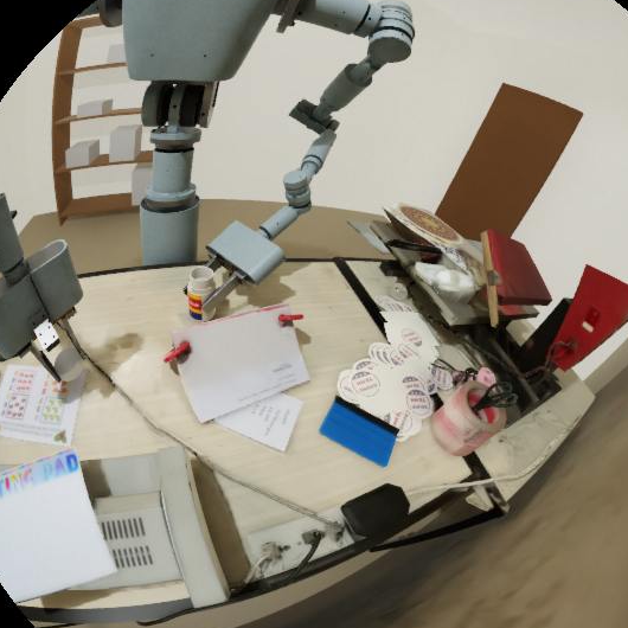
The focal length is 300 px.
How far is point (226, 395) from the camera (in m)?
0.444
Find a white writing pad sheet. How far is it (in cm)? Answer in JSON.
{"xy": [83, 538], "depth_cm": 15.8}
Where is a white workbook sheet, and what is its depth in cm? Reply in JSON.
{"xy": [38, 395], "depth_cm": 29.2}
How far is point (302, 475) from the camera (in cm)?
41.7
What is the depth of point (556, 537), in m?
0.294
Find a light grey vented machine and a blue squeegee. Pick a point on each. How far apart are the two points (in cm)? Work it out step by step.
Light grey vented machine: at (125, 493), depth ≈ 24.7 cm
Blue squeegee: at (348, 429), depth ≈ 49.5 cm
Difference across the image ≈ 26.8 cm
Depth difference = 49.5 − 24.7 = 24.8 cm
Straight-line distance = √(difference across the image² + depth difference²) = √(26.8² + 24.8²) = 36.5 cm
